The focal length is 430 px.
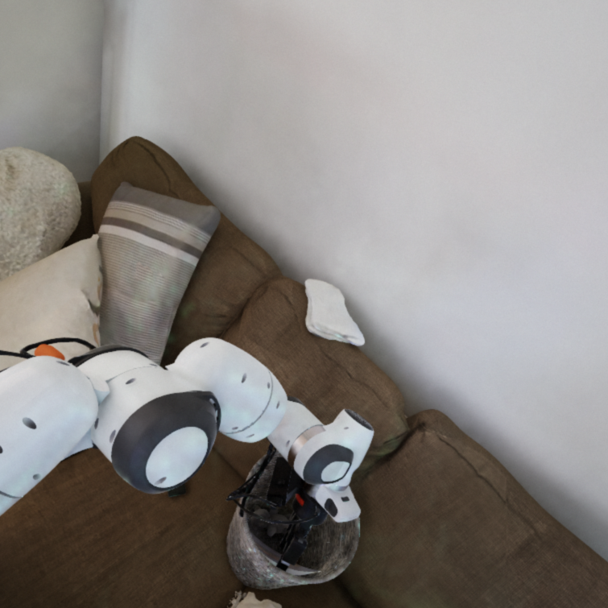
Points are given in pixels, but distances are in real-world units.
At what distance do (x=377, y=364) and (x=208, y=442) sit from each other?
3.003 ft

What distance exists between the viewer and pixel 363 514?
3.462 feet

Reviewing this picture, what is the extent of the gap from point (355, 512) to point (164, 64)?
1.405m

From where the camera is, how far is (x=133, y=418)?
42.7 cm

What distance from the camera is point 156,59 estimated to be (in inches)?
55.07

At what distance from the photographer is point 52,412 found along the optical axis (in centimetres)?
39.4

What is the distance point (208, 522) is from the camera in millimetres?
1092

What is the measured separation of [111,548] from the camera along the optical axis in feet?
3.195

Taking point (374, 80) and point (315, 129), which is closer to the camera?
point (374, 80)

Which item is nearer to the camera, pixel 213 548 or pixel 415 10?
pixel 415 10

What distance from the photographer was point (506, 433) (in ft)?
3.720

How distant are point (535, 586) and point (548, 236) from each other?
0.729 metres

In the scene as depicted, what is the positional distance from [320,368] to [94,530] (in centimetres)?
64.0

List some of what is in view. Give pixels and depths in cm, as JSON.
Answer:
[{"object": "white folded cloth", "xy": [332, 318], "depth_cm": 113.7}]

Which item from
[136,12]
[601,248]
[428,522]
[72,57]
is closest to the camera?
[601,248]

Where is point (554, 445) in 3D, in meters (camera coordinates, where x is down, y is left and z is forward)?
(0.351, -0.620, 1.065)

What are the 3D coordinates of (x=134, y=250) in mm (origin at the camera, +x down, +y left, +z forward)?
(-143, 450, 1143)

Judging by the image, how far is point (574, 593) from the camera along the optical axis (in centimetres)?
87.3
